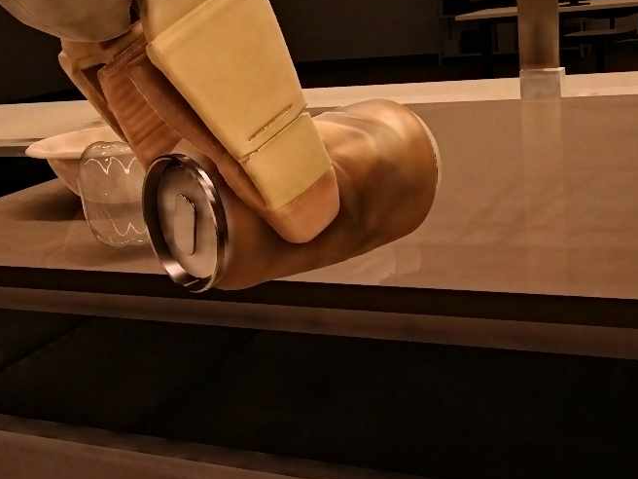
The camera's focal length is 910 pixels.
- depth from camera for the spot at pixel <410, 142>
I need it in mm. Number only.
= 378
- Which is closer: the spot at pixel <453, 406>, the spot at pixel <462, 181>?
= spot at pixel <462, 181>
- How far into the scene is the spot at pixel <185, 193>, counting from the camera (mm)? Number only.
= 345
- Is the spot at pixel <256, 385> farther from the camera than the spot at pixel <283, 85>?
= Yes.
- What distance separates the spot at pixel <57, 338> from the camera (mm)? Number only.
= 797
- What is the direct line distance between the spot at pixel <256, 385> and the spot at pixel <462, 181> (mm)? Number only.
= 358
